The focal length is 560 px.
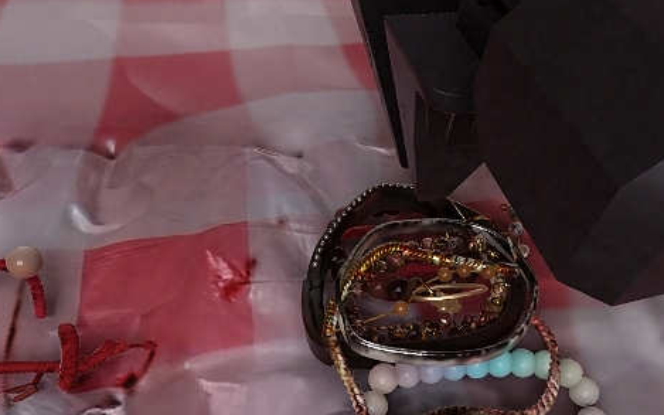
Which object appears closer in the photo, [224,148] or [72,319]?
[72,319]

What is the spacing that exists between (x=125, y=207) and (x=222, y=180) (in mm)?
39

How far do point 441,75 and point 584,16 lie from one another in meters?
0.040

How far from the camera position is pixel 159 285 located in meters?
0.202

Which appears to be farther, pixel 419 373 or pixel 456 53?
pixel 419 373

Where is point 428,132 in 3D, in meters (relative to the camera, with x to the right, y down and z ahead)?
(0.024, -0.019, 0.141)

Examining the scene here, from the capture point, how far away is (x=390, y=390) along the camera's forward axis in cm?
17.1

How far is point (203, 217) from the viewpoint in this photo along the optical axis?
224 millimetres

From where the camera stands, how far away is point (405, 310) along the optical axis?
182mm

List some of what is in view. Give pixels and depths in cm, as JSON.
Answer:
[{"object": "silver bangle", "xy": [368, 350], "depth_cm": 16.9}]

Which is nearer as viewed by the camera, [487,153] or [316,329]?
[487,153]

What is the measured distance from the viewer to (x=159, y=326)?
0.188 meters

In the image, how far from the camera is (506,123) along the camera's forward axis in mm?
82

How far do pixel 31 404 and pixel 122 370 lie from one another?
0.083ft

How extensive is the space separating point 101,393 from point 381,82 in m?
0.125

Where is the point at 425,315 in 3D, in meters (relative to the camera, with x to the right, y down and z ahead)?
(0.034, 0.039, 0.198)

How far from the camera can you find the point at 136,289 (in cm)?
20.0

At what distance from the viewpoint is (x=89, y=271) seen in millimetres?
208
